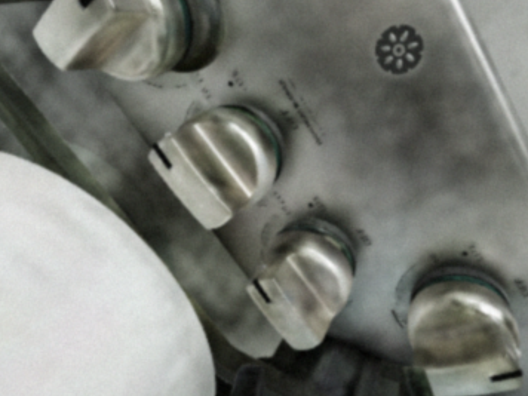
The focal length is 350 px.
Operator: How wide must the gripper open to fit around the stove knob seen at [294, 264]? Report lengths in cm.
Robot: 4.1 centimeters
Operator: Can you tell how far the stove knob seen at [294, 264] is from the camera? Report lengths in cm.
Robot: 14.2 centimeters
